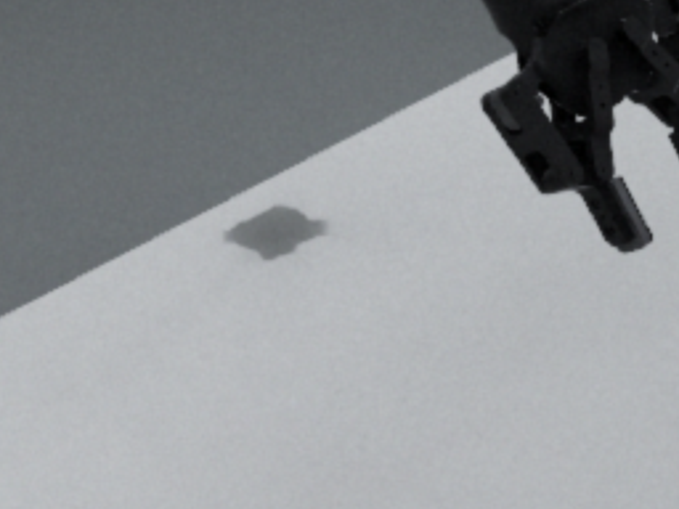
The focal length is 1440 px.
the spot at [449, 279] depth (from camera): 1.57 m
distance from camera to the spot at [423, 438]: 1.34 m
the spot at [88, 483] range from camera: 1.34 m
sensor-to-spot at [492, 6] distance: 0.71 m
